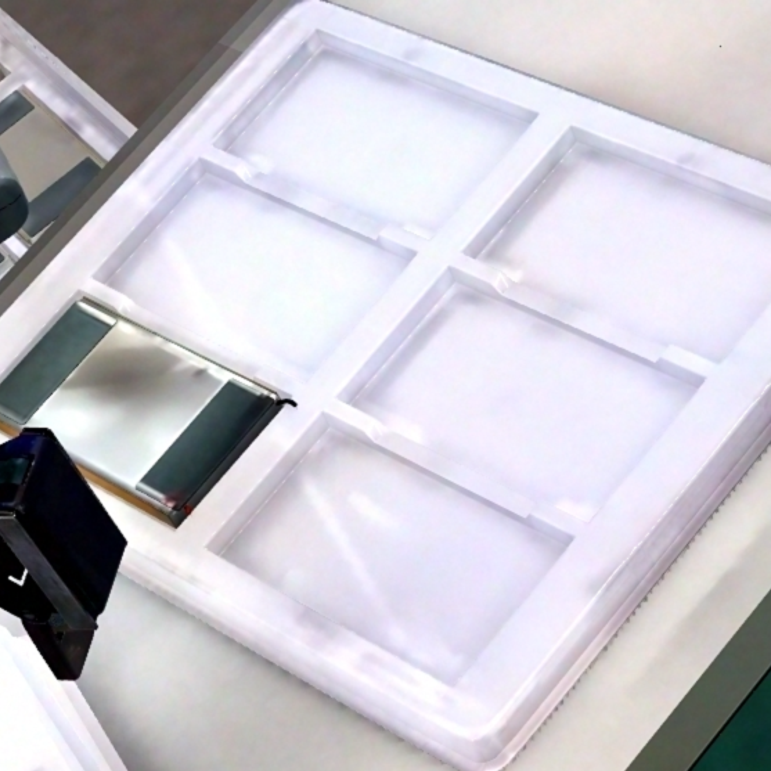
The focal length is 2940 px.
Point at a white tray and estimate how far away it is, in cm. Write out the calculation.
Location: (564, 260)
Endpoints: (191, 614), (606, 102)
Size in pixels = sqrt((606 - 191)^2 + (614 - 102)^2) = 659 px
Physical size: about 25.8 cm
Depth = focal length * physical size / size in pixels = 2940 * 25.8 / 659 = 115.1 cm
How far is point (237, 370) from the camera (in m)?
1.132
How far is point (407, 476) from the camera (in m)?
1.071
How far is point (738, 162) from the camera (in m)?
1.089
